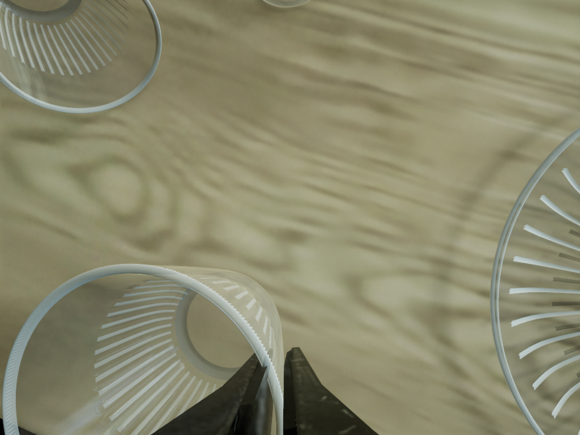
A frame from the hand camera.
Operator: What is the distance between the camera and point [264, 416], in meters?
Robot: 0.081 meters
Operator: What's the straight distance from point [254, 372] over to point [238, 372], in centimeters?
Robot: 0.4 centimeters
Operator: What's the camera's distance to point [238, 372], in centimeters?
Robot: 8.2 centimeters
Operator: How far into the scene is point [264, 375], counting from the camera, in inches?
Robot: 3.0 inches
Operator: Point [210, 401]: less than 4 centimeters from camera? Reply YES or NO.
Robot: NO
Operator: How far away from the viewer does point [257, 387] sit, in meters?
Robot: 0.067 meters
